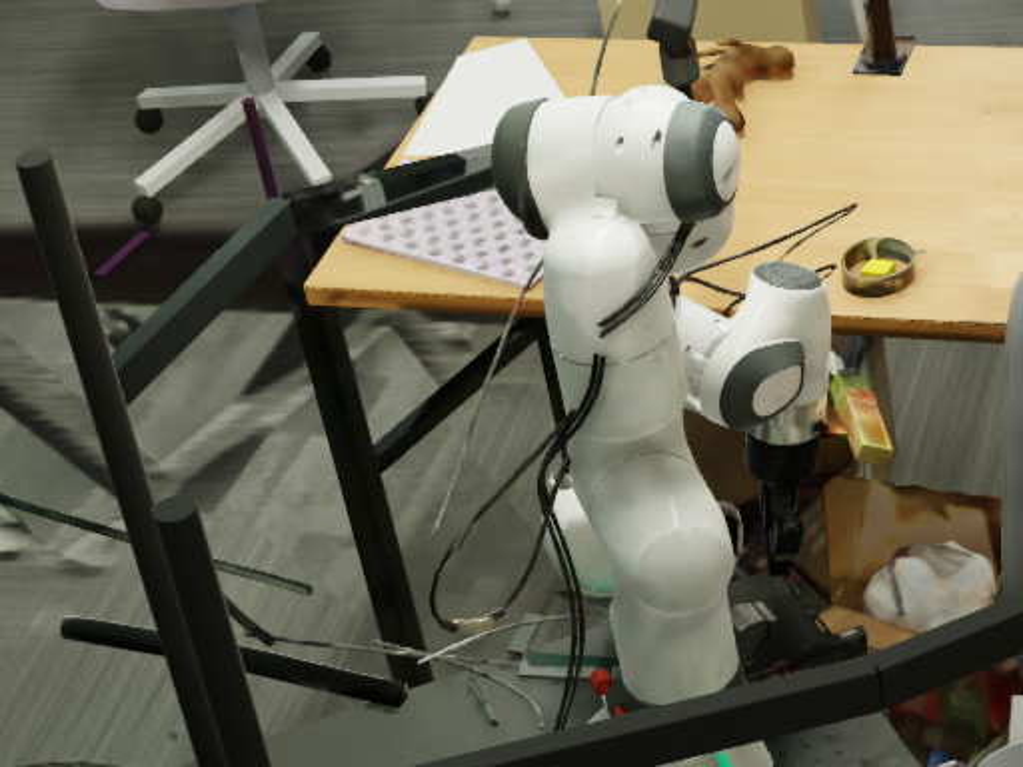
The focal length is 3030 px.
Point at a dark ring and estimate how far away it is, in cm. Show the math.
Location: (866, 248)
Edges: (841, 267), (914, 267)
Apparent size = 914 - 841 = 73 px
Real size ≈ 8.2 cm
Depth = focal length * real size / apparent size = 3030 * 8.2 / 73 = 340.4 cm
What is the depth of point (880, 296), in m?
3.402
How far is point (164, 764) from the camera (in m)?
4.323
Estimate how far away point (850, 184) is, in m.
3.611
